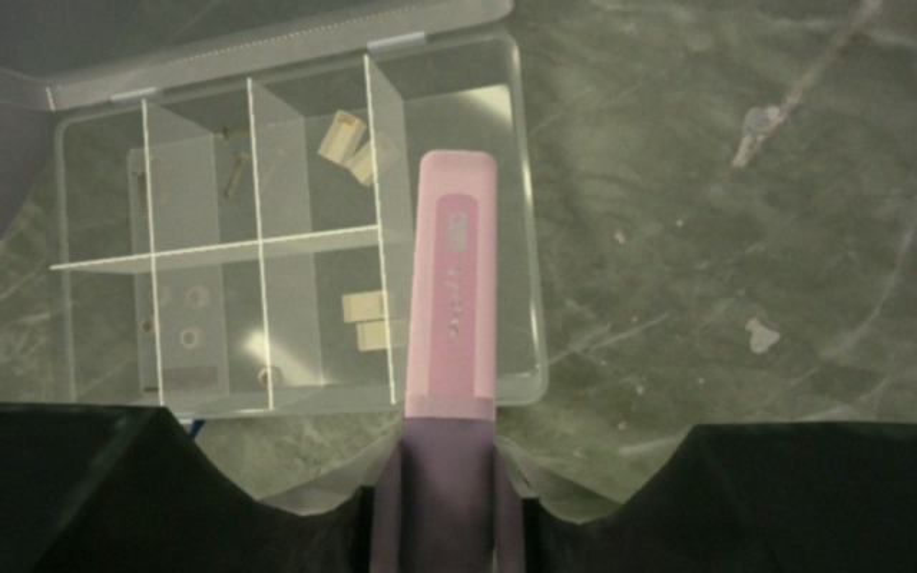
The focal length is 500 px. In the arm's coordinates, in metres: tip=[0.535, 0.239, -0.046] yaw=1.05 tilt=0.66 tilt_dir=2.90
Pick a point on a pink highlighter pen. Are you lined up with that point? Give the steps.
Pink highlighter pen: pixel (446, 284)
Spot straight below the gripper: (453, 426)
Gap right in the picture ≈ -0.002 m
Gap up in the picture ≈ 0.039 m
Picture right, in the arm's axes = (cos(yaw), sin(yaw)) = (cos(1.05), sin(1.05)) = (0.498, 0.867)
Picture up, in the arm's axes = (-sin(yaw), cos(yaw)) = (-0.867, 0.498)
Move = gap right × picture right + gap up × picture up = -0.002 × (0.498, 0.867) + 0.039 × (-0.867, 0.498) = (-0.035, 0.018) m
New position = tip + move = (0.535, 0.239) + (-0.035, 0.018) = (0.500, 0.257) m
Length of the move = √((-0.035)² + 0.018²) = 0.039 m
Lined up (within 0.02 m)? 0.039 ≥ 0.02, so no
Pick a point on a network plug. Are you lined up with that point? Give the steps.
Network plug: pixel (343, 148)
Spot straight below the gripper: (453, 426)
Gap right in the picture ≈ -0.064 m
Gap up in the picture ≈ 0.101 m
Picture right, in the arm's axes = (cos(yaw), sin(yaw)) = (cos(1.05), sin(1.05)) = (0.498, 0.867)
Picture up, in the arm's axes = (-sin(yaw), cos(yaw)) = (-0.867, 0.498)
Move = gap right × picture right + gap up × picture up = -0.064 × (0.498, 0.867) + 0.101 × (-0.867, 0.498) = (-0.119, -0.005) m
New position = tip + move = (0.535, 0.239) + (-0.119, -0.005) = (0.416, 0.234) m
Length of the move = √((-0.119)² + (-0.005)²) = 0.119 m
Lined up (within 0.02 m)? 0.119 ≥ 0.02, so no
